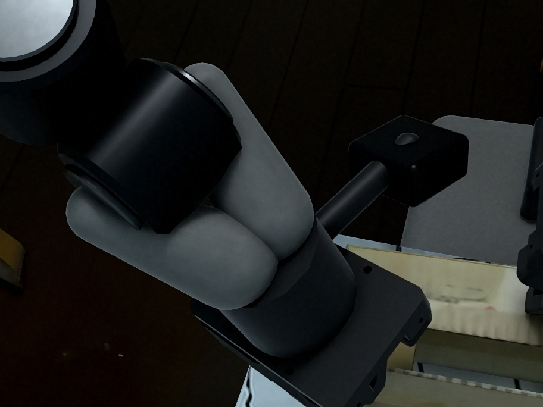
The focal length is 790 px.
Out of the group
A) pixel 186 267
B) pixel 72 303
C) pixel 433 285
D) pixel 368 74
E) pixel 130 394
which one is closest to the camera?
pixel 186 267

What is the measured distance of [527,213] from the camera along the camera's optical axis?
112.7 centimetres

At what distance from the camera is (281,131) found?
5.079 ft

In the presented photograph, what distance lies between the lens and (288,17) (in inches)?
67.90

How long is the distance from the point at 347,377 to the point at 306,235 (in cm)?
6.2

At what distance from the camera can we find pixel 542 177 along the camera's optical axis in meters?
0.421

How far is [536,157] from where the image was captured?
1.099m

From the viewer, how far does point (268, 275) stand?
0.310m

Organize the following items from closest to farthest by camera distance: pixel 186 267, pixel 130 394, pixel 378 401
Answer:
pixel 186 267 < pixel 378 401 < pixel 130 394

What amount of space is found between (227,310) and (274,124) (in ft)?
4.121

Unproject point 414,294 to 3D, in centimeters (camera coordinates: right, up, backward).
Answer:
(6.0, -3.9, -33.8)

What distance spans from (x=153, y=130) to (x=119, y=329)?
1116mm

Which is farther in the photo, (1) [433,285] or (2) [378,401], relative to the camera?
(1) [433,285]

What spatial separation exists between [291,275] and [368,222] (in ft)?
3.628

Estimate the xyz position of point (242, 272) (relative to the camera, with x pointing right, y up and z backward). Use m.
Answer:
(-0.011, -0.026, -0.302)

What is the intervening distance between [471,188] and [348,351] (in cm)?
89.3

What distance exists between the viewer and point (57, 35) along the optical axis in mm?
261

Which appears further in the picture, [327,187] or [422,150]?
[327,187]

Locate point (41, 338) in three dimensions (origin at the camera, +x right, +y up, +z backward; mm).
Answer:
(-400, -235, -1360)

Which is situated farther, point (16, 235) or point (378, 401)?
point (16, 235)

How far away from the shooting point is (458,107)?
1.524 m

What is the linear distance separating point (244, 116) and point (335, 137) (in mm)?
1222

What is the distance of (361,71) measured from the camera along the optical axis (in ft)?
5.280
